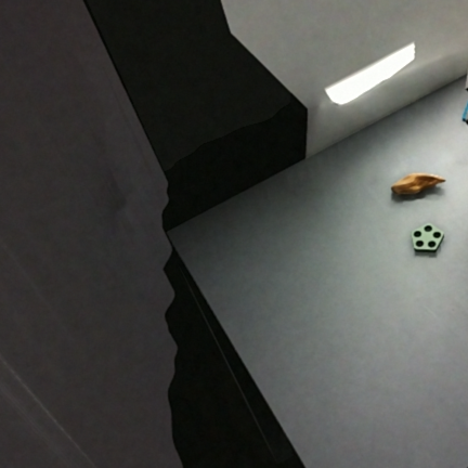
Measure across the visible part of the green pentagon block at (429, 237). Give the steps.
True size ≈ 4.8 cm
Endpoints: (411, 237), (443, 237)
Apparent size = 443 - 411 = 32 px
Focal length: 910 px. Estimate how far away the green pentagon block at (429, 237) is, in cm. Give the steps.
Depth = focal length * true size / apparent size = 910 * 4.8 / 32 = 136.5 cm
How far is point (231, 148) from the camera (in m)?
2.608
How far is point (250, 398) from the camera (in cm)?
175.9
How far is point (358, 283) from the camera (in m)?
1.350
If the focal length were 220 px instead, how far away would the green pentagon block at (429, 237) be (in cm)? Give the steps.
Depth = focal length * true size / apparent size = 220 * 4.8 / 32 = 33.0 cm
